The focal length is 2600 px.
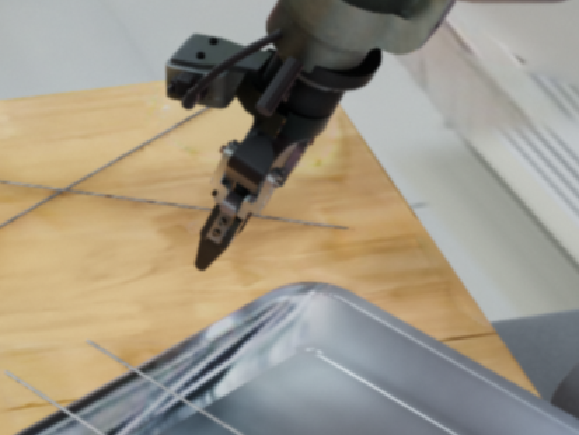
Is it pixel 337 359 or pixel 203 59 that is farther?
pixel 337 359

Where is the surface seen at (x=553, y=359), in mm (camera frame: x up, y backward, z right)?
(-120, -2197, 222)

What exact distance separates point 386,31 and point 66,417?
12.03 inches

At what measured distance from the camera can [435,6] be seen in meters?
1.513

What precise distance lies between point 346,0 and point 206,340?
10.50 inches

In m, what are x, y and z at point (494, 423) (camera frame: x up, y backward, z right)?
(-0.129, -1.641, 0.129)

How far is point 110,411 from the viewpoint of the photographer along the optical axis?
1609 millimetres

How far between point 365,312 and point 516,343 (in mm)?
546

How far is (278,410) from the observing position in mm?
1672

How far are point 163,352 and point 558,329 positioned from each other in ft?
2.214

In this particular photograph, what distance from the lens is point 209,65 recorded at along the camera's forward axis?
5.250 ft

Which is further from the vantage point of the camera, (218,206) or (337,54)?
(218,206)

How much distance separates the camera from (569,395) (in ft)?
6.795

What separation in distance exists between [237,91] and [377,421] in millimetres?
237

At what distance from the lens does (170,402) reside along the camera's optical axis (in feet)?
5.403

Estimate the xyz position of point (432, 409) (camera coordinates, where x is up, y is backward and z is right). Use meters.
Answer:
(-0.123, -1.672, 0.092)

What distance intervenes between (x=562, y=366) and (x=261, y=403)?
569 millimetres

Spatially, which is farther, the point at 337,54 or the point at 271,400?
the point at 271,400

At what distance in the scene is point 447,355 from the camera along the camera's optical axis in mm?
1660

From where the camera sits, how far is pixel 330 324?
1717 mm

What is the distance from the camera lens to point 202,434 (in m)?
1.647
